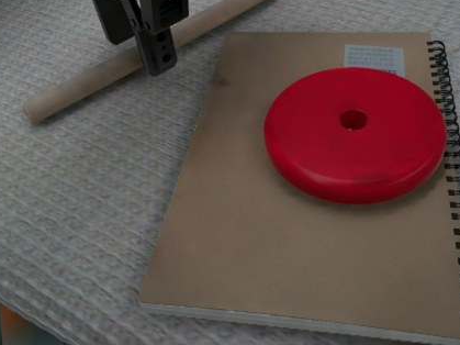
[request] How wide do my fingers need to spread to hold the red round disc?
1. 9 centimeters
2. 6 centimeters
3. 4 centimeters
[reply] 1
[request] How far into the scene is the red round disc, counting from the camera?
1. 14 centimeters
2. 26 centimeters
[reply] 2
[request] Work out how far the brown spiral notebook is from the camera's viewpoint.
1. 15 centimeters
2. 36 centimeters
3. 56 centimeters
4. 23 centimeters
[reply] 4
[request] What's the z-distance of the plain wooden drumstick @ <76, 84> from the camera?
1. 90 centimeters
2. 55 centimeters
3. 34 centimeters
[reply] 3
